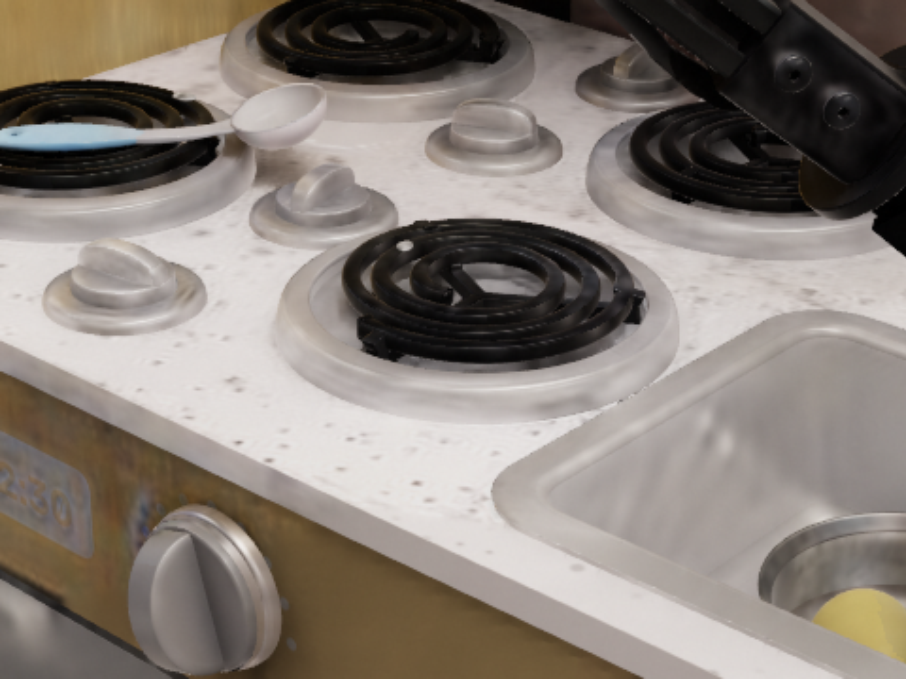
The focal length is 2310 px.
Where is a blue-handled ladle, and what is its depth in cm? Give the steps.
Pixel: (302, 112)
Opposite edges: (64, 150), (326, 110)
Size in pixels = √((326 − 64)² + (150 − 110)²) = 265 px
Real size ≈ 9.7 cm
Depth = focal length × real size ÷ size in pixels = 2310 × 9.7 ÷ 265 = 84.6 cm
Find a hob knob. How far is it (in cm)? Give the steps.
Pixel: (520, 127)
Opposite edges: (451, 126), (537, 126)
Size in pixels = 537 − 451 = 86 px
Real size ≈ 3.5 cm
Depth = focal length × real size ÷ size in pixels = 2310 × 3.5 ÷ 86 = 94.0 cm
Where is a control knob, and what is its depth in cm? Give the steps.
Pixel: (212, 630)
Opposite edges: (128, 597), (251, 597)
Size in pixels = 251 − 128 = 123 px
Real size ≈ 3.8 cm
Depth = focal length × real size ÷ size in pixels = 2310 × 3.8 ÷ 123 = 71.4 cm
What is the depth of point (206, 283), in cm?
80.1
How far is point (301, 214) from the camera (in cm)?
83.3
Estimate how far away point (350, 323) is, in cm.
76.2
